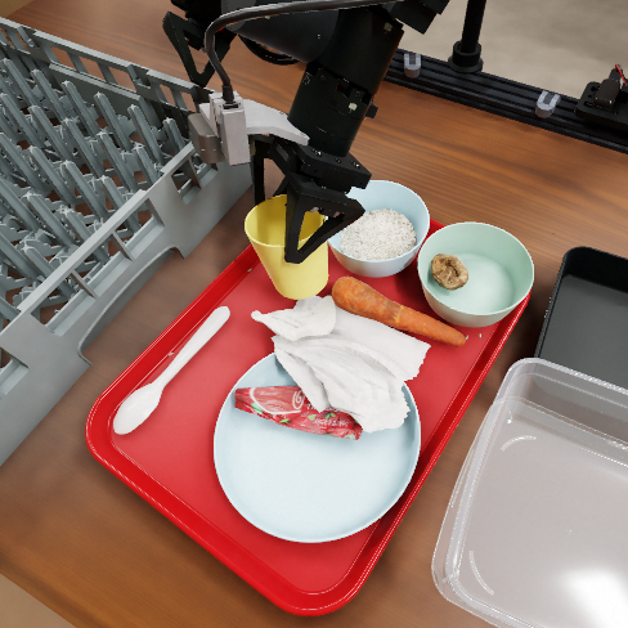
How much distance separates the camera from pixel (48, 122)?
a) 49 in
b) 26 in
b) 26 in
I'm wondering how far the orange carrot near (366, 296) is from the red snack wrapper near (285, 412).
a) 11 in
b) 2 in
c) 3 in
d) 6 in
d) 6 in
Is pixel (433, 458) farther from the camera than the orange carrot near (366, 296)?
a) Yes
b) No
b) No
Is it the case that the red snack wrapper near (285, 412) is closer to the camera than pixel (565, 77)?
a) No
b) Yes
b) Yes
